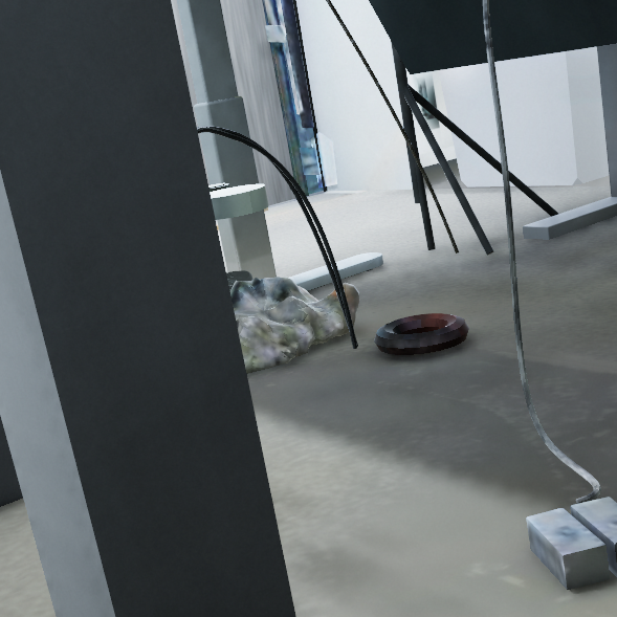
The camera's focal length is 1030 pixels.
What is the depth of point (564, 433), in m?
1.093
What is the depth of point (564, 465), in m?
1.014
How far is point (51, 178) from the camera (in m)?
0.644
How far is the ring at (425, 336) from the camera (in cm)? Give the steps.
Physical size ≈ 13.8 cm
Edges: (374, 341), (469, 327)
Size in pixels = √((469 - 374)² + (341 - 327)²) = 96 px
Distance from the camera = focal length × physical size / size in pixels = 1030 × 13.8 / 96 = 148.1 cm
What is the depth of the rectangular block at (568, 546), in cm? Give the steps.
Physical size ≈ 4.5 cm
Edges: (546, 567), (588, 529)
Size in pixels = √((588 - 546)² + (567 - 529)²) = 57 px
Distance from the camera = focal length × physical size / size in pixels = 1030 × 4.5 / 57 = 81.3 cm
